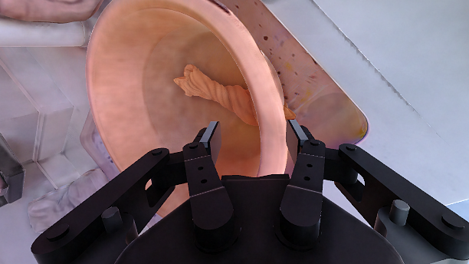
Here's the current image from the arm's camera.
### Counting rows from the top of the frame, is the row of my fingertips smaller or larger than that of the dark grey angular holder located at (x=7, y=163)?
The row number is smaller for the fingertips.

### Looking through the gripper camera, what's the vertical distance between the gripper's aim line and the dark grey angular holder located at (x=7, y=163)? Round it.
Target offset 11 centimeters down.

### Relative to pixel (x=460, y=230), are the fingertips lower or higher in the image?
The fingertips are higher in the image.

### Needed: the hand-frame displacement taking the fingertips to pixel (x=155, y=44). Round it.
16 centimeters left, 7 centimeters up and 19 centimeters forward from the fingertips.

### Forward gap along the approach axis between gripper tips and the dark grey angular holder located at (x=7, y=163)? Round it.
Something like 13 centimeters.

